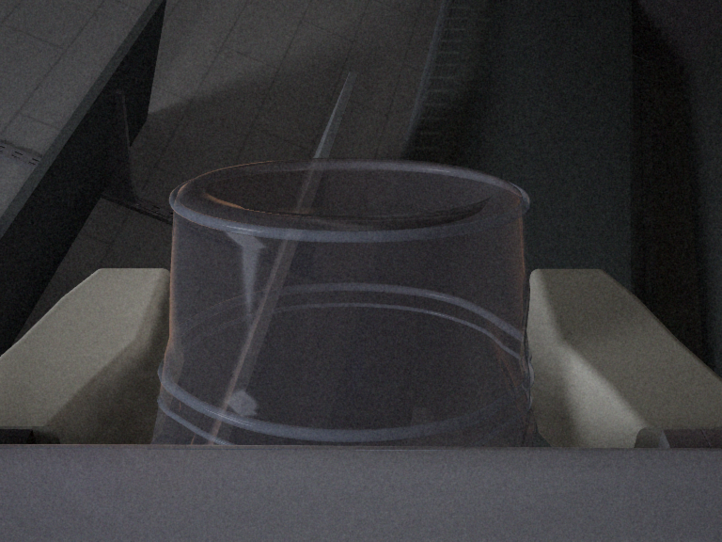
Compute the depth of the point at <116, 316> in camera coordinates. (Unit: m)

roughly 0.14 m

does the point at <599, 111> sit further than 0.97 m away from the lens

yes

I'm trying to figure out how much farther back the point at <268, 64> is than the point at <13, 72>. Any idea? (Unit: m)

roughly 0.26 m

Would you say the point at <594, 66> lies more than 0.79 m from where the camera is?

yes

Depth to the point at <254, 160>, please. (Unit: m)

roughly 1.62 m

Please estimate how far the point at <13, 72> lies from the point at <268, 64>. (Unit: m)

roughly 0.54 m

If I'm looking through this camera, how far away is the point at <1, 194>? (Unit: m)

roughly 1.38 m

